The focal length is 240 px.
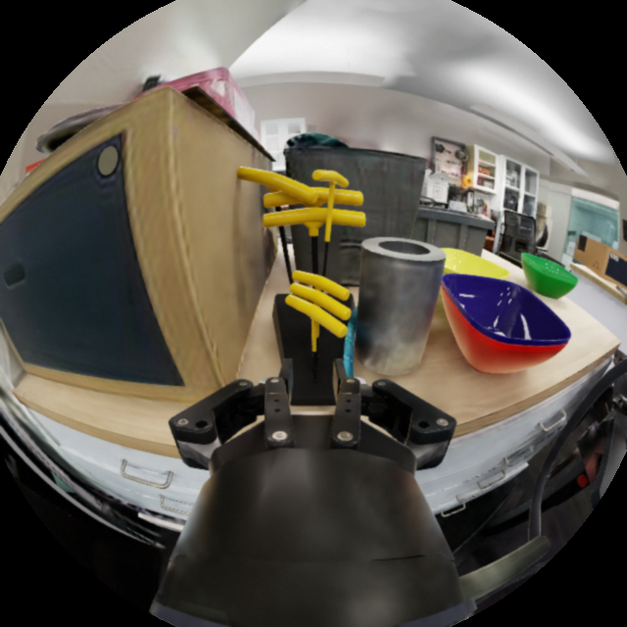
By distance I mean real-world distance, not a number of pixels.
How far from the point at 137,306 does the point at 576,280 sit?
3.199ft

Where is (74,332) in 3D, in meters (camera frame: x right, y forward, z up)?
(-0.291, 0.181, -0.023)

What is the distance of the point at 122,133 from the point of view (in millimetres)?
98

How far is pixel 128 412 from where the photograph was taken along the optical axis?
220 mm

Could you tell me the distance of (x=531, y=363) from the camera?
8.33 inches

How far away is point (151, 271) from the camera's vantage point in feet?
0.521

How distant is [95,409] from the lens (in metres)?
0.212

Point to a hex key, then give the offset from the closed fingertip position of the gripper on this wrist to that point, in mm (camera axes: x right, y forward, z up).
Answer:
(333, 322), offset (17, 5, 38)

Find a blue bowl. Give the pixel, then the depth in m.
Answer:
[515, 319], 0.313 m

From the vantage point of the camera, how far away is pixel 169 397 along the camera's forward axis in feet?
0.772

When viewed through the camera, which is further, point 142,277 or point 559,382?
point 559,382

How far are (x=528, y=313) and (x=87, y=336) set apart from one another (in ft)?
2.122

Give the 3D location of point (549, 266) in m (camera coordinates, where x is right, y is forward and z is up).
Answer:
(0.851, 0.534, 0.168)

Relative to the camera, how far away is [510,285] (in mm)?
330

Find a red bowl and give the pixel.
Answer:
(505,358)

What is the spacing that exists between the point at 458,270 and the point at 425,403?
22.23 inches

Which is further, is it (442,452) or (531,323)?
(531,323)

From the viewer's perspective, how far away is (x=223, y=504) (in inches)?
1.45

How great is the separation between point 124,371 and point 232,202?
0.834ft

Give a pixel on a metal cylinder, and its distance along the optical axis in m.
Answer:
(387,277), 0.229 m

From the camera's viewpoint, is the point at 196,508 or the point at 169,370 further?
the point at 169,370
